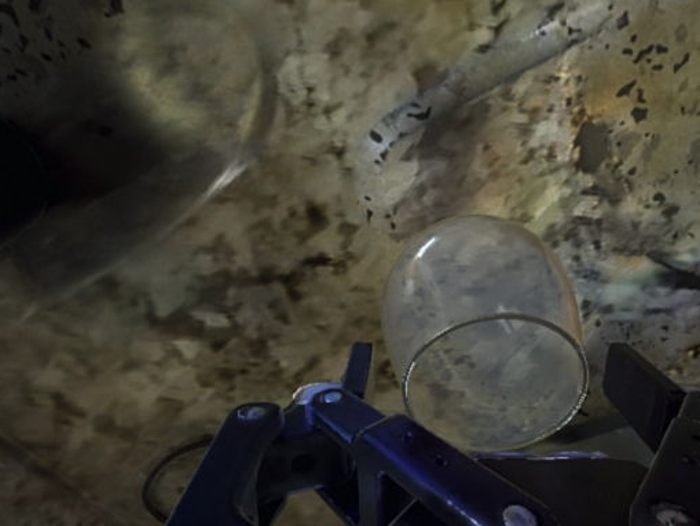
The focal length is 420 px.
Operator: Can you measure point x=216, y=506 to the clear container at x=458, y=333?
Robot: About 17.0 cm.
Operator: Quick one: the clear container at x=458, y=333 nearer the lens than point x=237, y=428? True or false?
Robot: False.
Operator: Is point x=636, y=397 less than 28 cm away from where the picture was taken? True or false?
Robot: True.
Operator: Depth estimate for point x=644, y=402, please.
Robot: Roughly 11.5 cm from the viewpoint.
